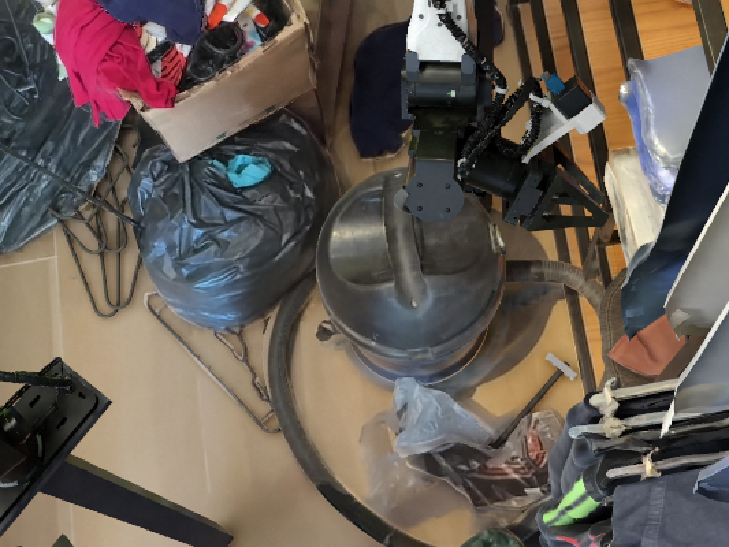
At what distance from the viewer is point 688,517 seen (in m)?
0.978

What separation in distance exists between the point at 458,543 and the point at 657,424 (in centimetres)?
98.2

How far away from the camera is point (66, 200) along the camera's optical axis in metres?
2.267

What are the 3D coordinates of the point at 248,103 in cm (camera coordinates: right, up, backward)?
(-19.8, 29.0, -191.9)

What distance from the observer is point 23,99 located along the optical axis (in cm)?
210.1

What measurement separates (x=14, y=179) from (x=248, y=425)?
0.669 m

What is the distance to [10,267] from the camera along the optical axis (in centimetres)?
229.1

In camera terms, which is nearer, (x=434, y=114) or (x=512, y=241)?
(x=434, y=114)

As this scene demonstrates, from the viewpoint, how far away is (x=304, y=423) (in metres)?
2.126

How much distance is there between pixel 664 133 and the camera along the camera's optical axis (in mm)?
1094

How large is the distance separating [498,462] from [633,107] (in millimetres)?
1035

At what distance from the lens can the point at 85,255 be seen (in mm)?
2282

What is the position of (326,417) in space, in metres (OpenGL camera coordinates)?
(-0.072, -0.272, -2.125)

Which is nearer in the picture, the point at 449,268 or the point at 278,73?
the point at 449,268

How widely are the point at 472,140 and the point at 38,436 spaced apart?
0.541 metres

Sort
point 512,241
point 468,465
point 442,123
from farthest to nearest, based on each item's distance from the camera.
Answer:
point 512,241
point 468,465
point 442,123

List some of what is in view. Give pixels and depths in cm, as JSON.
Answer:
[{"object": "plastic bag", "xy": [519, 477], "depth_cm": 203.6}, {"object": "grey vacuum hose", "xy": [328, 488], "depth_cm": 202.7}, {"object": "cardboard box", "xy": [185, 130], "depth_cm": 188.8}]

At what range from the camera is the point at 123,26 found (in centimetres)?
176.2
